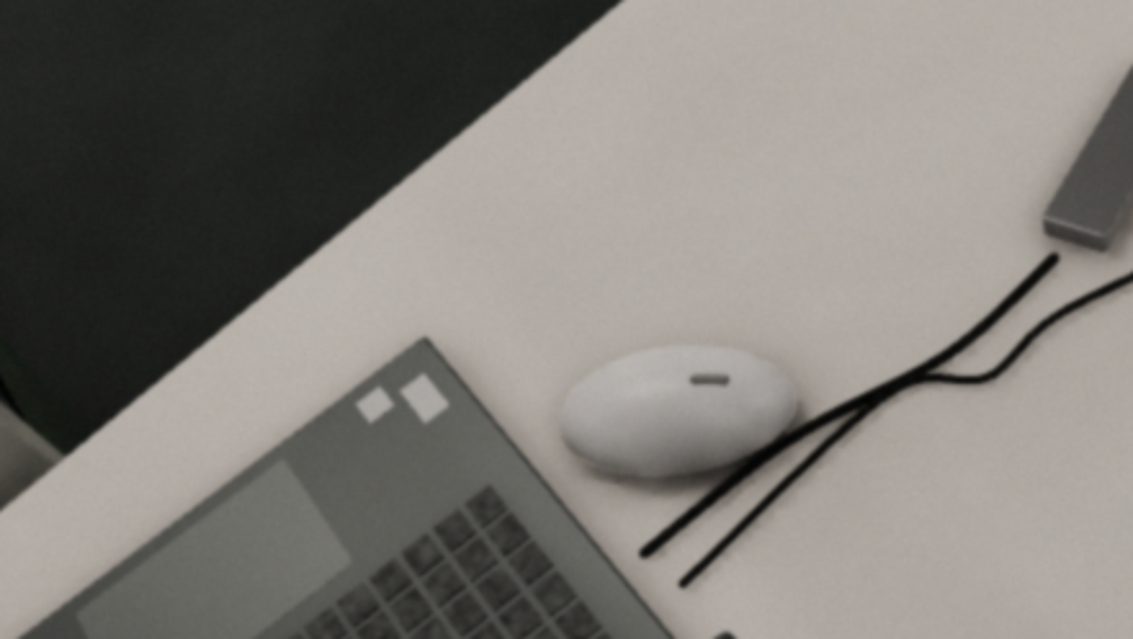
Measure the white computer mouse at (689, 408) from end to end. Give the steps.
Real size ~ 10.5 cm
Opposite edges: (559, 421), (795, 398)
Size in the image = sqrt((795 - 559)**2 + (421 - 398)**2) = 237 px
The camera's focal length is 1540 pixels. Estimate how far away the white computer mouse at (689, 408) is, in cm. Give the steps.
Distance from the camera = focal length * real size / size in the image = 1540 * 10.5 / 237 = 68.2 cm
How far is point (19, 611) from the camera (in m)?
0.730
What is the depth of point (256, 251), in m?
1.898
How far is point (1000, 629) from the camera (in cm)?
59.9
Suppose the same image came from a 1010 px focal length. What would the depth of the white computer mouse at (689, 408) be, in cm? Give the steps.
Distance from the camera = focal length * real size / size in the image = 1010 * 10.5 / 237 = 44.7 cm
